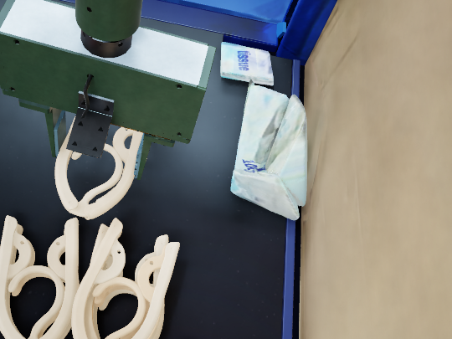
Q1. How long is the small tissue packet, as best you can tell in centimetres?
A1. It comes to about 6.2 centimeters.

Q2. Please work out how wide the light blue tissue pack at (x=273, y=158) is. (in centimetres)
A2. 7.5 centimeters

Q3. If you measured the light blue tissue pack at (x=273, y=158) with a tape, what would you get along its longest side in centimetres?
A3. I'd guess 12.8 centimeters.

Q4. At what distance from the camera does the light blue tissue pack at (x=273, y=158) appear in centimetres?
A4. The camera is 58.4 centimeters from the light blue tissue pack at (x=273, y=158).

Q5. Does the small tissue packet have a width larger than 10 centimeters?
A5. No.

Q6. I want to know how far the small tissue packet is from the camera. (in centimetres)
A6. The depth is 67.6 centimeters.

